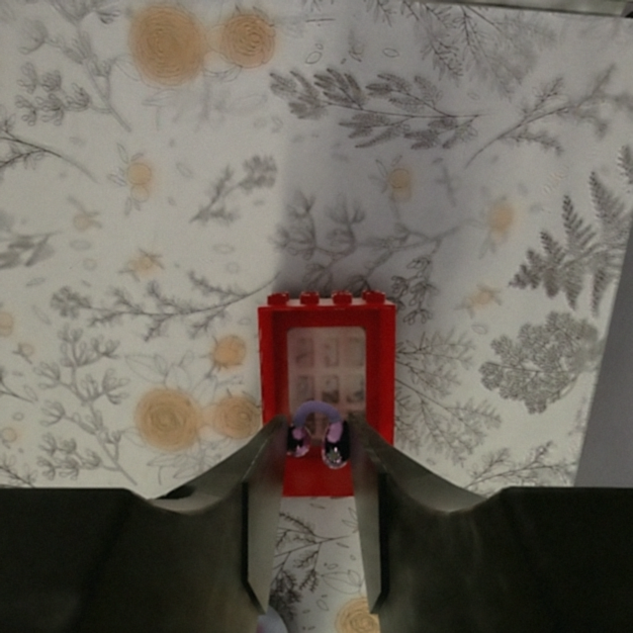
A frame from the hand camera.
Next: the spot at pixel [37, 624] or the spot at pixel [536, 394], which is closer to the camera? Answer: The spot at pixel [37, 624].
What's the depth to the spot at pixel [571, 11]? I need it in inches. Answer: Approximately 7.5 inches.
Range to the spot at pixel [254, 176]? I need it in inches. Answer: Approximately 7.2 inches.
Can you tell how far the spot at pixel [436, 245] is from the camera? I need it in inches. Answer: Approximately 7.4 inches.
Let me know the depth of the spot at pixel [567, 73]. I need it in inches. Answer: Approximately 6.9 inches.
